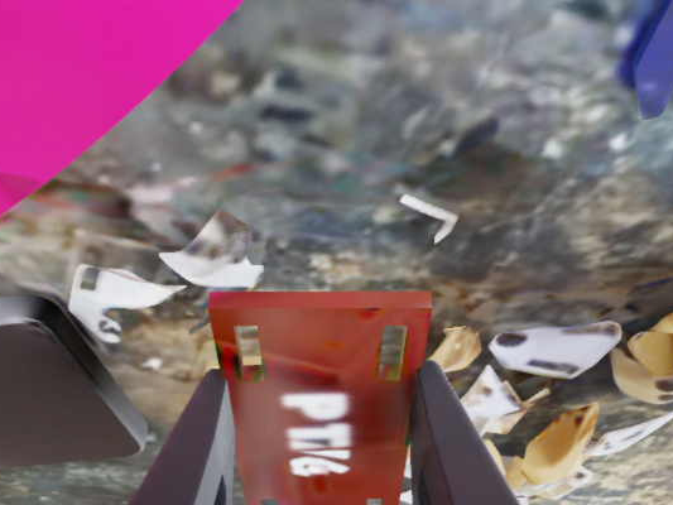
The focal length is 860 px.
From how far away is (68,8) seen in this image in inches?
5.93

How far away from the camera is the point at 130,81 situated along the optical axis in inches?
6.45

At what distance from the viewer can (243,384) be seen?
4.87 inches

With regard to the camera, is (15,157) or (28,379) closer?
(15,157)

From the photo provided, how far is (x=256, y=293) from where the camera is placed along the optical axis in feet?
0.361

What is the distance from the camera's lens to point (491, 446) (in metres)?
0.254

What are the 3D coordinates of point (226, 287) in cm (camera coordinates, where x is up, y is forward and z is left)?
(-0.8, 20.6, 2.6)

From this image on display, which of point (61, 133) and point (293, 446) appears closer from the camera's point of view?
point (293, 446)

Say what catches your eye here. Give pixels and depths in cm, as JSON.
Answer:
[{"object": "white scrap", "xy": [539, 355], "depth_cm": 22.1}, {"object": "brown scrap", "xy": [575, 426], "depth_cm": 25.1}, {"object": "curved scrap", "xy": [224, 235], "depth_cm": 18.7}, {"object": "black smartphone", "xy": [58, 410], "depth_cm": 24.7}]

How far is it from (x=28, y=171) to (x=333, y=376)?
0.096 m

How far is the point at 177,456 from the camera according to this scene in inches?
4.13

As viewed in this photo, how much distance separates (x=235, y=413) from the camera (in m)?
0.131

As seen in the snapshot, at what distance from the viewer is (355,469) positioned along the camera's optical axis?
5.79 inches

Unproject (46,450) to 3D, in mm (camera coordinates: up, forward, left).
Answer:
(-62, 267, 91)

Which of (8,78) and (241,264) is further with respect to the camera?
(241,264)

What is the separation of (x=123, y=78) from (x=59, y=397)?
0.113 m

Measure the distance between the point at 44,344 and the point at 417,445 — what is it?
130 millimetres
